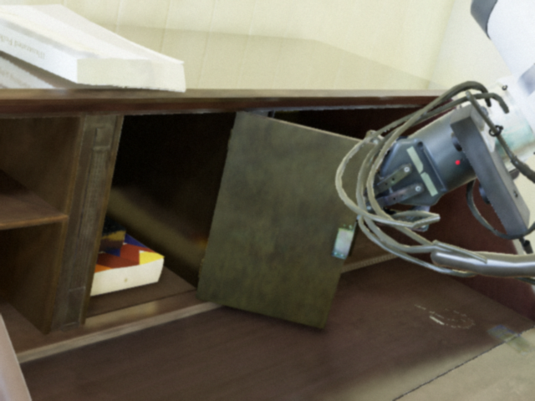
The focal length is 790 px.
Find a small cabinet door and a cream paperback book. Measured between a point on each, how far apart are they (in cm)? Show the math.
Small cabinet door: pixel (272, 264), depth ≈ 87.7 cm
Cream paperback book: pixel (127, 63), depth ≈ 68.4 cm
Gap in the image plane ≈ 22.9 cm
Depth gap = 87.7 - 68.4 = 19.3 cm
Total distance = √(gap in the image plane² + depth gap²) = √(22.9² + 19.3²) = 29.9 cm
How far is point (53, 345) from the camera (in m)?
0.746
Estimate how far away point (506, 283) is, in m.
1.090
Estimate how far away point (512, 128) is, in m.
0.798
